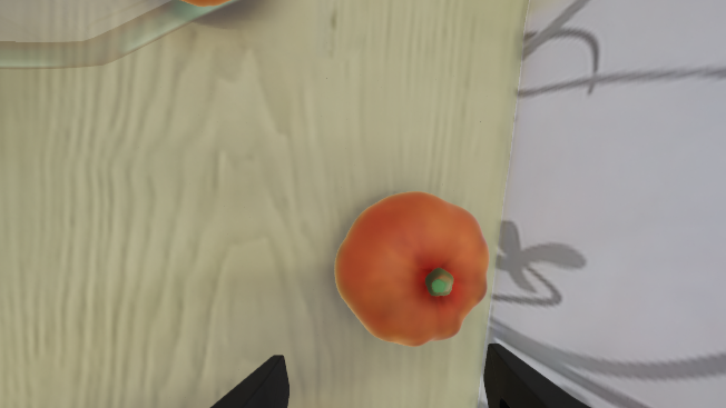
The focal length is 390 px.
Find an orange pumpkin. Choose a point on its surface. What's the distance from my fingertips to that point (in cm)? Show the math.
Where the fingertips would meet: pixel (385, 367), depth ≈ 11.0 cm
Orange pumpkin: pixel (405, 287), depth ≈ 17.9 cm
Ahead = object depth - fingertip depth = 17.9 - 11.0 = 6.9 cm
Right of the fingertips ≈ 0.8 cm
Down from the fingertips ≈ -1.8 cm
Total distance = √(ahead² + right² + down²) = √(6.9² + 0.8² + (-1.8)²) = 7.2 cm
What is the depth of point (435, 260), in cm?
18.7
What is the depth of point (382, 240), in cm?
17.9
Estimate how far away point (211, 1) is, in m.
0.16
